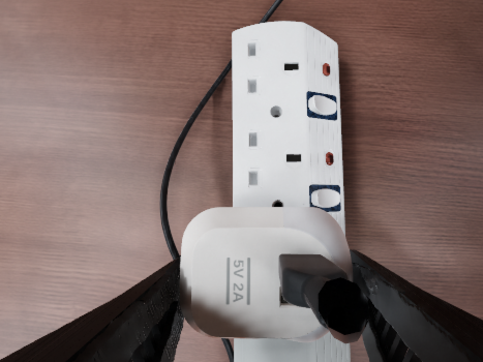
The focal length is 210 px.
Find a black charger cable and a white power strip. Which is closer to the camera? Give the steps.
Black charger cable: at (348, 326), depth ≈ 2.9 cm
White power strip: at (298, 113), depth ≈ 12.1 cm
Comparison: 2.9 < 12.1
Closer to the camera: black charger cable
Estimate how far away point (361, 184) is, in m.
0.143
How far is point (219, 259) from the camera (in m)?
0.071
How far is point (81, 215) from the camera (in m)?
0.148
